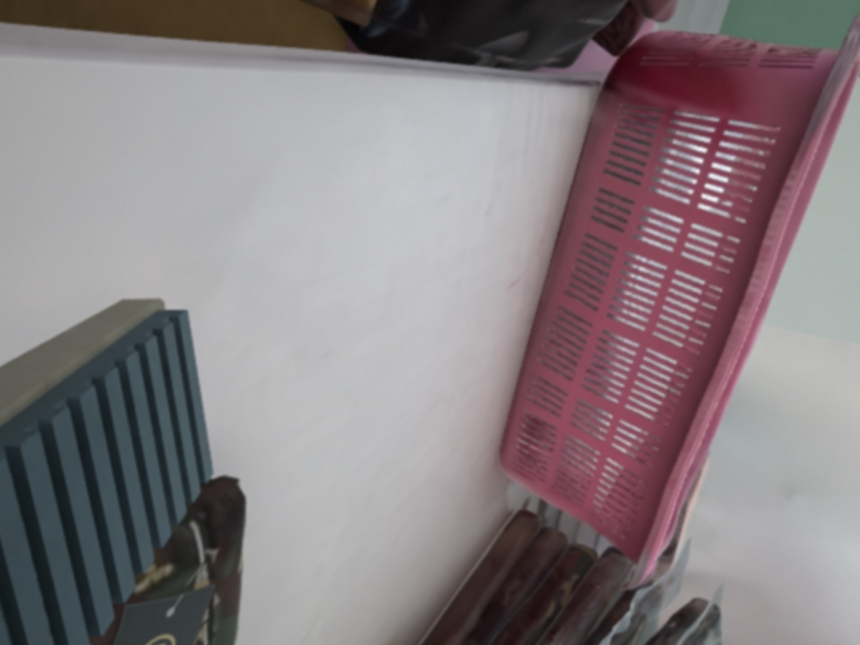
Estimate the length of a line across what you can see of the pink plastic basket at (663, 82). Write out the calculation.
Physical size ≈ 42.0 cm
Opposite edges: (562, 510), (747, 39)
Size in the image = sqrt((747 - 562)^2 + (510 - 39)^2) = 506 px
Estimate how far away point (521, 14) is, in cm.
49.8
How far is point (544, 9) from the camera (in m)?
0.503
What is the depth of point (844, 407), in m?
1.795
